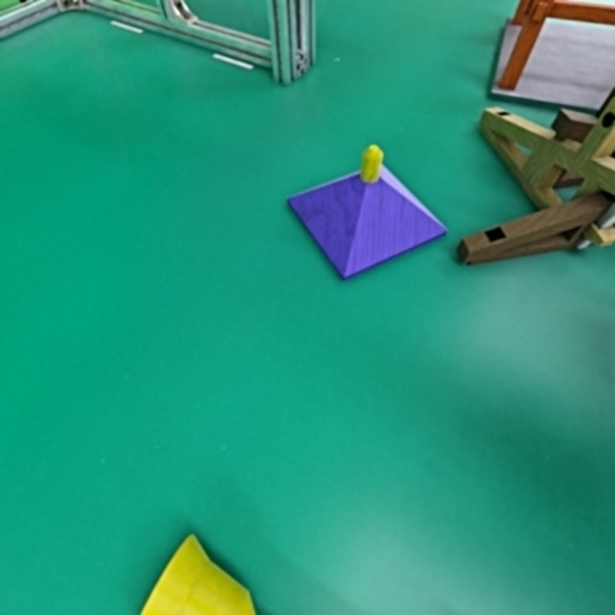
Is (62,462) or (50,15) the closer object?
(62,462)

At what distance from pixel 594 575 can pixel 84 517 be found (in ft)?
0.856

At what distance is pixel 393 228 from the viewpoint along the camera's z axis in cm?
27.7

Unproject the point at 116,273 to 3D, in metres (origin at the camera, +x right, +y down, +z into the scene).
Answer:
(-0.148, -0.026, 0.284)

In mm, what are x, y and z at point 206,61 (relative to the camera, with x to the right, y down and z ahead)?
(-125, -304, 455)

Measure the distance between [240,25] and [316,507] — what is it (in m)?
0.592

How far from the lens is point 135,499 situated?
0.202 m

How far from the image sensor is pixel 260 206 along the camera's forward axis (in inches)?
12.56

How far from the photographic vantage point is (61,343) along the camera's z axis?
25.3 centimetres

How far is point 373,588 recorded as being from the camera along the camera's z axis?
17.9 centimetres

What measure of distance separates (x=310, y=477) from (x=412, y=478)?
0.057 metres

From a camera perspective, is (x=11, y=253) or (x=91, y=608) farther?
(x=11, y=253)

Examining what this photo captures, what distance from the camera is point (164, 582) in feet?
0.480

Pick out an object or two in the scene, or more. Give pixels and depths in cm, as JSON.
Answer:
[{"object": "metal stand", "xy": [280, 57], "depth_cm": 40.6}, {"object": "square pyramid", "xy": [370, 211], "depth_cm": 27.0}]

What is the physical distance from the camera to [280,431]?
21.9 cm

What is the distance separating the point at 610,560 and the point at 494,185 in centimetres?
27.4

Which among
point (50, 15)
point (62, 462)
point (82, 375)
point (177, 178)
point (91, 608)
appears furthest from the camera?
point (50, 15)

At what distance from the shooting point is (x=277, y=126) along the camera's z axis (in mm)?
380
